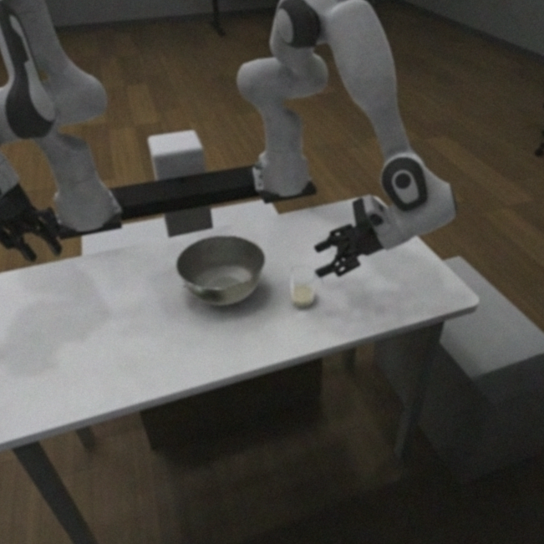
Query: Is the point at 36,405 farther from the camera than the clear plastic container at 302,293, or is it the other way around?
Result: The clear plastic container at 302,293 is farther.
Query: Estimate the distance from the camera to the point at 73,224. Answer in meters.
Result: Around 1.41 metres.
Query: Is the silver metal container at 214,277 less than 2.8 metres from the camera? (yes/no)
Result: Yes
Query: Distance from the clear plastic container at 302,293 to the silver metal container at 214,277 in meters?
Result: Just about 0.26 metres.
